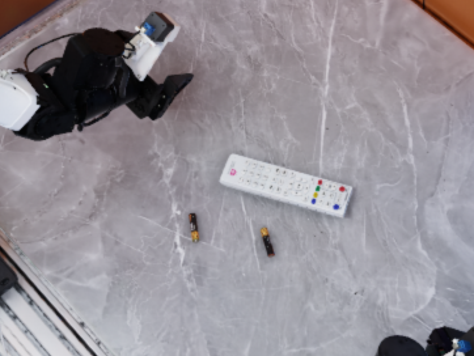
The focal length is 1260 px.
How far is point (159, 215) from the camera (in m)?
1.773
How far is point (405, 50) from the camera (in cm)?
192.0
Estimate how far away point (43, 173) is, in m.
1.823
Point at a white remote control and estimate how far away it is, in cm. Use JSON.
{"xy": [301, 183], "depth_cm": 176.7}
